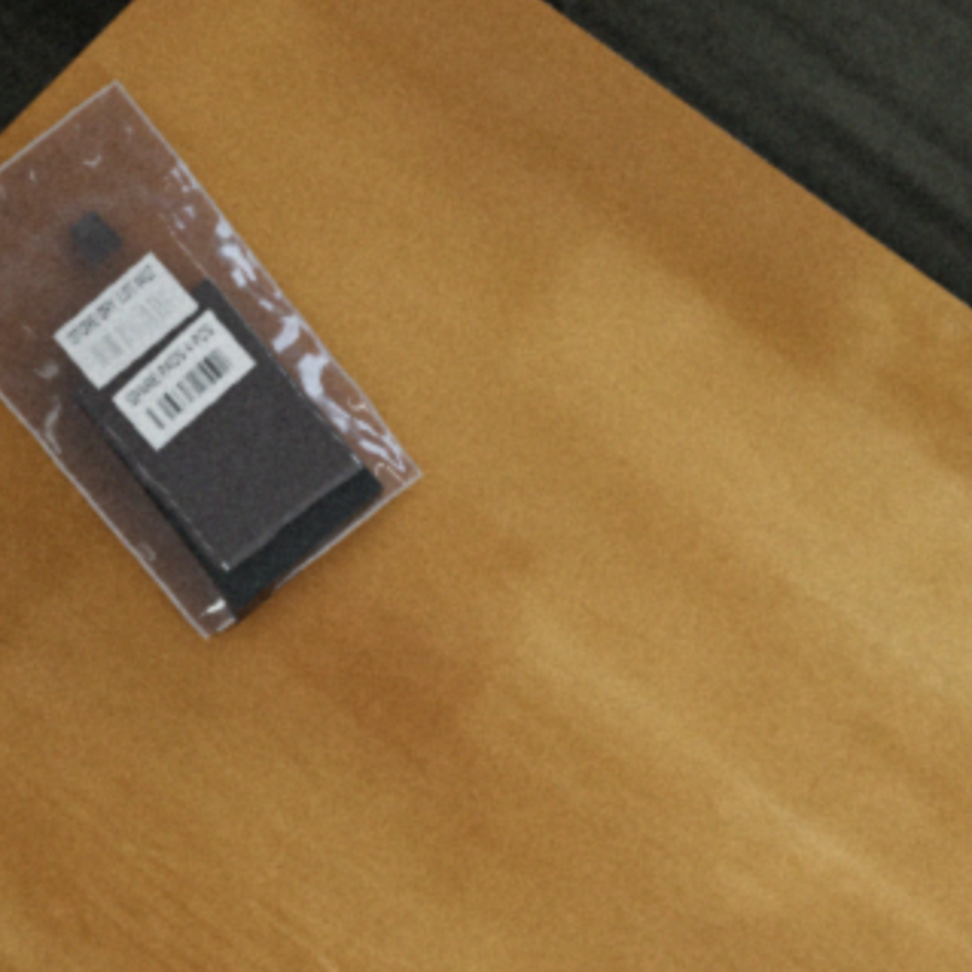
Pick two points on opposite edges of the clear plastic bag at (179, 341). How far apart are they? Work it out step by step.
Physical size ~ 11.5 cm
Opposite edges: (46, 450), (266, 271)
Size in pixels = sqrt((266 - 46)**2 + (450 - 271)**2) = 284 px
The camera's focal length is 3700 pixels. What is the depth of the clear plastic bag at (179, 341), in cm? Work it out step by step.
Depth = focal length * physical size / size in pixels = 3700 * 11.5 / 284 = 149.8 cm
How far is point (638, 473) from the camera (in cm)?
143.6
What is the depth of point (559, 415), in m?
1.443
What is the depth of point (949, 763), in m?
1.399
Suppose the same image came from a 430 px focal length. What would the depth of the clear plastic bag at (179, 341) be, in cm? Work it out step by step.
Depth = focal length * physical size / size in pixels = 430 * 11.5 / 284 = 17.4 cm
